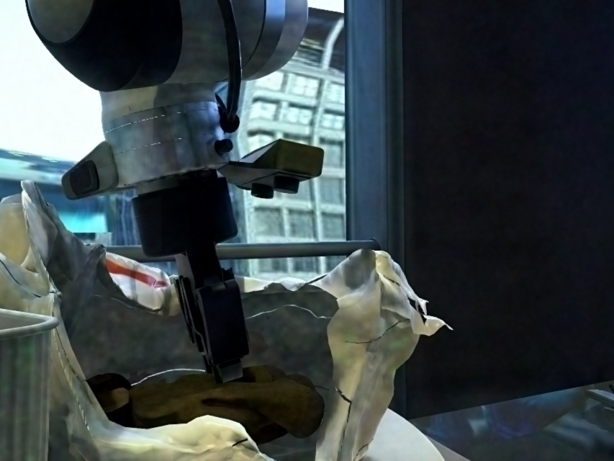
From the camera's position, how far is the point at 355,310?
43.9cm

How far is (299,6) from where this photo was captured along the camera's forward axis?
0.409m

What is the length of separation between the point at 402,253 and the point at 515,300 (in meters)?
0.462

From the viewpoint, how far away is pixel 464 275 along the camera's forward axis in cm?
176.1

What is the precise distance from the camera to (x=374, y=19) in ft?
5.436

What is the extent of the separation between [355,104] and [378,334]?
53.48 inches

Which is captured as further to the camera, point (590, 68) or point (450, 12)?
point (590, 68)

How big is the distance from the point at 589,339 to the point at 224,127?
1962 millimetres

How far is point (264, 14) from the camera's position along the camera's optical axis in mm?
384

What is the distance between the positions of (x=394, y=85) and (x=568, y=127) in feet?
2.361

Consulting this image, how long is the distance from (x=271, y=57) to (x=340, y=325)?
188mm

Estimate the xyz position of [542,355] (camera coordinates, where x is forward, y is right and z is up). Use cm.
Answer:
(194.2, 72.2, -38.3)

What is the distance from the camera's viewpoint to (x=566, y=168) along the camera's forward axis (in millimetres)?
2014

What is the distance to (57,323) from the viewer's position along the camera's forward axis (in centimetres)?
28.6

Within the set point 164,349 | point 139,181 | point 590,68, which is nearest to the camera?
point 139,181

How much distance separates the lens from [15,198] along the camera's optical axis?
0.484 m

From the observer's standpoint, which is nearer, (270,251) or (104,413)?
(104,413)

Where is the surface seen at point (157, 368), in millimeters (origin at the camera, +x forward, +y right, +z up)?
(646, -153, -142)

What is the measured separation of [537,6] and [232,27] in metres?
1.856

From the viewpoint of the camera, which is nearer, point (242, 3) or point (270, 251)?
point (242, 3)

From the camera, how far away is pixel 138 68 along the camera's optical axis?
33.2 cm

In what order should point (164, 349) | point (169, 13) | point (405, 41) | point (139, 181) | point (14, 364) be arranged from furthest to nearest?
point (405, 41)
point (164, 349)
point (139, 181)
point (169, 13)
point (14, 364)

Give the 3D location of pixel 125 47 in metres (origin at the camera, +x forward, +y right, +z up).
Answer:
(0.322, -0.093, 0.094)
